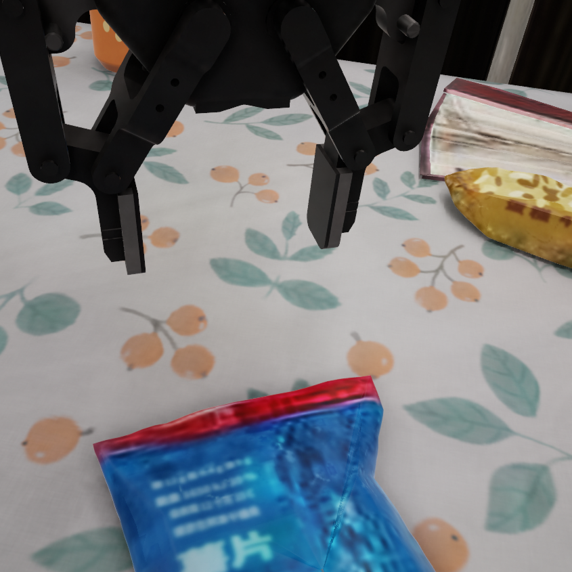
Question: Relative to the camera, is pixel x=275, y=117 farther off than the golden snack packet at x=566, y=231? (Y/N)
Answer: Y

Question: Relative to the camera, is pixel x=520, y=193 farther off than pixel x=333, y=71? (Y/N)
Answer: Y

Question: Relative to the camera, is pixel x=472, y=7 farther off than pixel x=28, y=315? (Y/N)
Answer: Y

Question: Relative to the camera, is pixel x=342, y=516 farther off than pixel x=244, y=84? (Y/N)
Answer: Y

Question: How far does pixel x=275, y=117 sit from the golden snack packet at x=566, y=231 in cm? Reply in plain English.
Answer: In the real scene, the golden snack packet at x=566, y=231 and pixel x=275, y=117 are separated by 25.2 centimetres, point to point.

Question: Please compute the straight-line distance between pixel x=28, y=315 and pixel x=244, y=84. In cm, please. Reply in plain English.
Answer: A straight line from pixel x=28, y=315 to pixel x=244, y=84 would be 19.6 centimetres long.

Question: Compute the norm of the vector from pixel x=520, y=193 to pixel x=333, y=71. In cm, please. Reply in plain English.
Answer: Pixel x=520, y=193 and pixel x=333, y=71 sit about 26.1 centimetres from each other.

